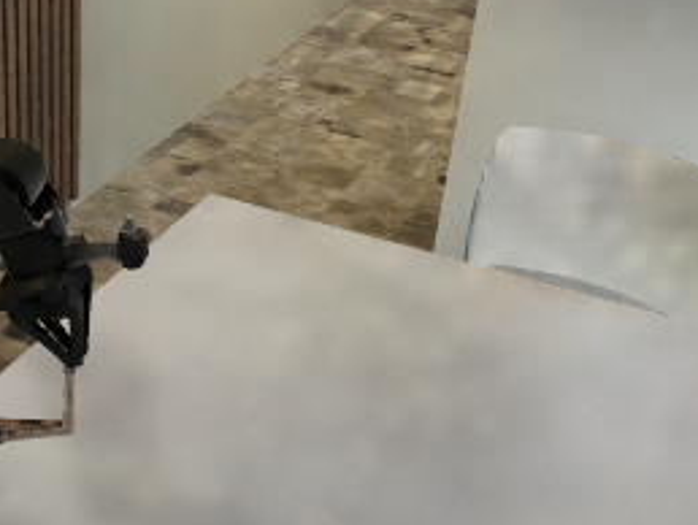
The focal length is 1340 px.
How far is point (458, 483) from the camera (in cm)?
152.9
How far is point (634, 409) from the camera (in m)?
1.687
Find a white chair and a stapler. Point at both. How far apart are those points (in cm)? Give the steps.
White chair: pixel (685, 261), depth ≈ 229.6 cm
Stapler: pixel (41, 431), depth ≈ 128.1 cm
Offset across the image ≈ 98.3 cm
Depth offset = 229.6 - 128.1 = 101.5 cm
Distance = √(offset across the image² + depth offset²) = √(98.3² + 101.5²) = 141.3 cm
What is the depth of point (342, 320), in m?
1.809
